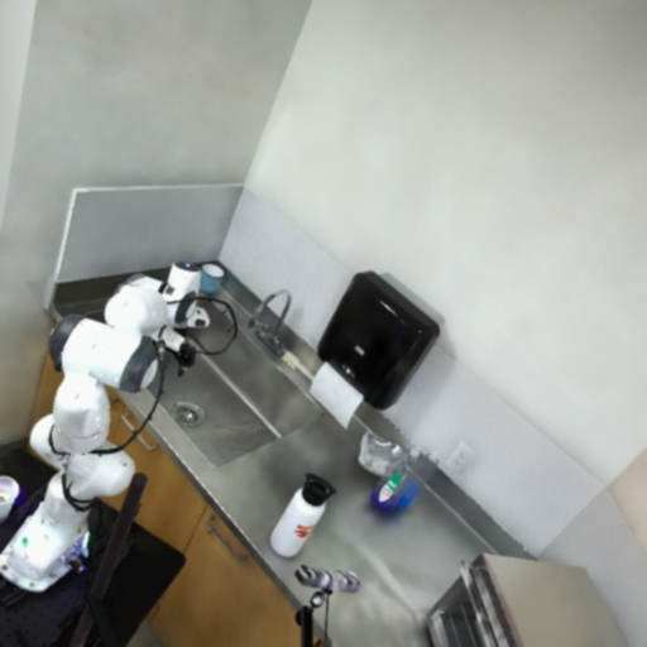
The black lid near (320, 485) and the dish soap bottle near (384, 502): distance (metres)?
Just about 0.42 m.

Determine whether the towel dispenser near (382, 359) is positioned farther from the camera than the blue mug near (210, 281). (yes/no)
No.

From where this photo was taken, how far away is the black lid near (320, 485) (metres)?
1.72 m from the camera.

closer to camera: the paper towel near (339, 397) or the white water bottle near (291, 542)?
the white water bottle

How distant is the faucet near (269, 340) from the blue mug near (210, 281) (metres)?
Around 0.37 m.

